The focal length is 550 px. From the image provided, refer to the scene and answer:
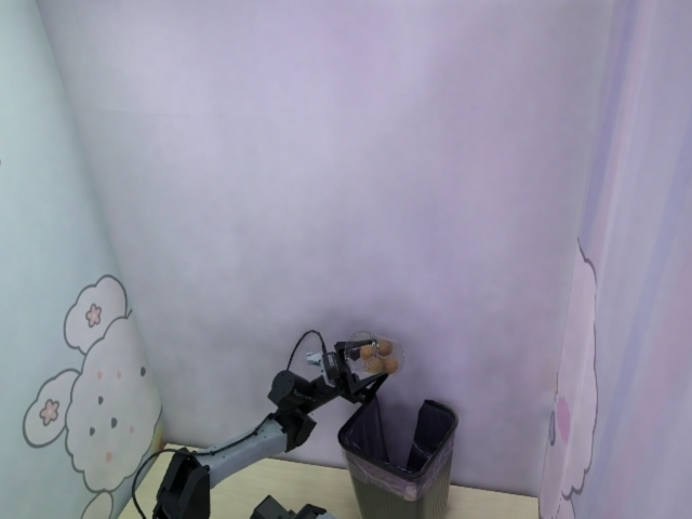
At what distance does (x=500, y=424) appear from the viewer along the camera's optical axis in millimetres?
1254

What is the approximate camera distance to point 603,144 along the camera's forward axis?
859mm

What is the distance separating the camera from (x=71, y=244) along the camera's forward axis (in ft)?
3.950

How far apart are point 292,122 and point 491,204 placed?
1.292ft

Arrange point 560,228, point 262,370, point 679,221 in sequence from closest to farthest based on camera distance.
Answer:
point 679,221
point 560,228
point 262,370

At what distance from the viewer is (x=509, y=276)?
1.063m

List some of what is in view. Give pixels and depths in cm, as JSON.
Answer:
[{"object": "purple bin liner", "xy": [389, 484], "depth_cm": 113.7}]

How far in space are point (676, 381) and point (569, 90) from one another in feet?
1.680

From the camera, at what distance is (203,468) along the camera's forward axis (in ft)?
3.318

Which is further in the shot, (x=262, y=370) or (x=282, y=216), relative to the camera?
(x=262, y=370)

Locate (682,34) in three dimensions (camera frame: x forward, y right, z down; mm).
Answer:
(540, 336, -225)

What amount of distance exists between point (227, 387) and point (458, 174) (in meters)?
0.807

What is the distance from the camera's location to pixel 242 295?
1.262 meters

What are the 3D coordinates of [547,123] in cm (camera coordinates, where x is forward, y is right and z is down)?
(91.1, 33.6, -22.6)

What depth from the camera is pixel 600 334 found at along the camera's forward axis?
809mm

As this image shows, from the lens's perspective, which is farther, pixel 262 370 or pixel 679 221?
pixel 262 370

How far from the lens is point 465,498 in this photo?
1.357m

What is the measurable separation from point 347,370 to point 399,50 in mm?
638
